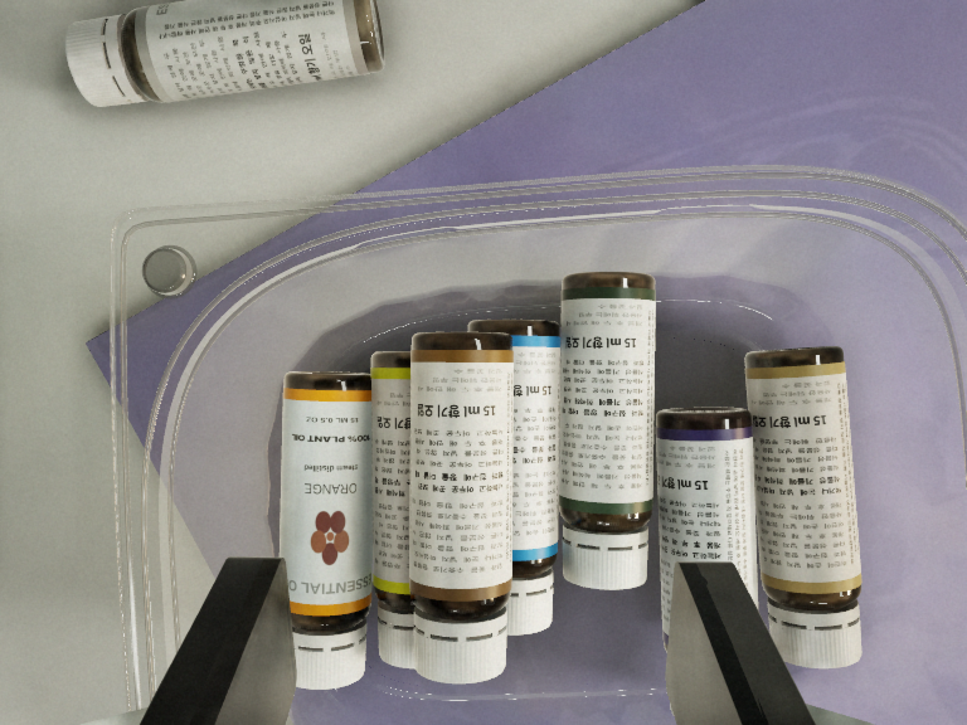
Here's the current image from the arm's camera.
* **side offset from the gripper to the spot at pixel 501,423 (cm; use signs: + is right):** 0.4
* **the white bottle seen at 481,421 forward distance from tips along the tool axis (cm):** 6.7
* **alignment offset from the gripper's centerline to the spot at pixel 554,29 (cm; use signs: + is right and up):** 2.0, 8.3
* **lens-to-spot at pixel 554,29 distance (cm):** 22.5
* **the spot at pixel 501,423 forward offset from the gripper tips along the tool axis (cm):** 7.0
